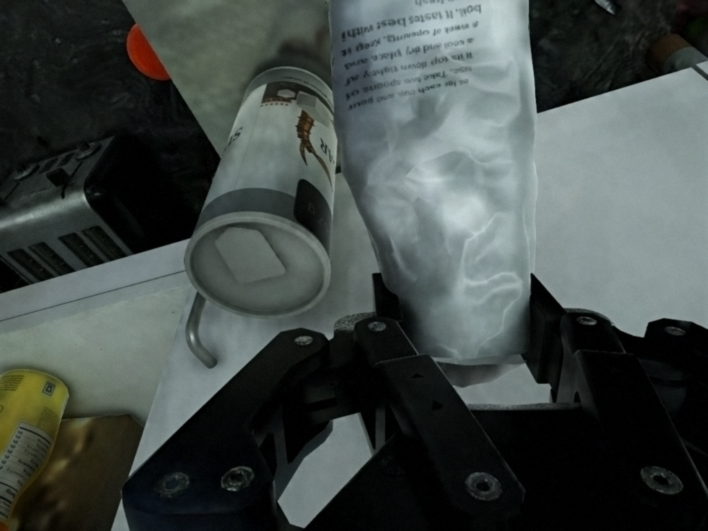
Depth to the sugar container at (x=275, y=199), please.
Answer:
24.6 cm
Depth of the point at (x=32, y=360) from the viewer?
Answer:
49.6 cm
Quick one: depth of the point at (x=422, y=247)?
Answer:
14.7 cm
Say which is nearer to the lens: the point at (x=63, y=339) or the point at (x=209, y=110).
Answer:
the point at (x=209, y=110)
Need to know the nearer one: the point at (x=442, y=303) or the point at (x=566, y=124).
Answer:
the point at (x=442, y=303)
